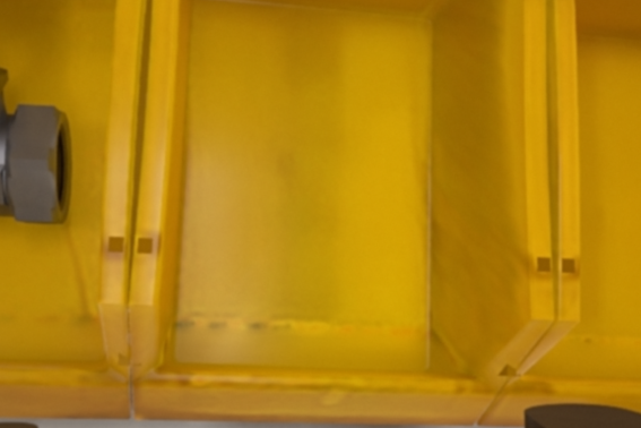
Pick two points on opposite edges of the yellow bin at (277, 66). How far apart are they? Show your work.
Real span ≈ 11.8 cm
Edge pixels: (143, 129), (546, 138)
Span in pixels = √((546 - 143)² + (138 - 129)²) = 403 px
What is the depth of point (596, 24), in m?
0.309
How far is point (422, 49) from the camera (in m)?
0.306
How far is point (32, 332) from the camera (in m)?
0.270
